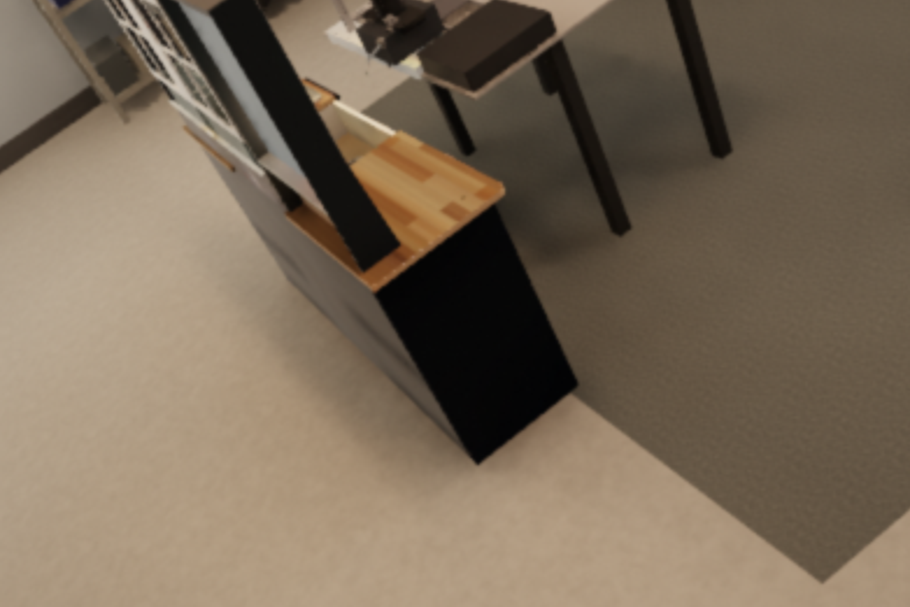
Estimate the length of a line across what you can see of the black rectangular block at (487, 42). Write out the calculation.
Actual size ≈ 24.1 cm
Opposite edges: (437, 78), (537, 7)
Size in the image = √((537 - 437)² + (78 - 7)²) = 123 px
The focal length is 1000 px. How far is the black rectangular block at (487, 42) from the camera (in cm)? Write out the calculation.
Depth = focal length · actual size / size in the image = 1000 · 24.1 / 123 = 195.9 cm
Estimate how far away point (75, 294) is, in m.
3.381
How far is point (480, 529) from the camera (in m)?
1.885
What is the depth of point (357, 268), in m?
1.728
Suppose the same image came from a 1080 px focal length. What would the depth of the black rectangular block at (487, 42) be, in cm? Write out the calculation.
Depth = focal length · actual size / size in the image = 1080 · 24.1 / 123 = 211.6 cm
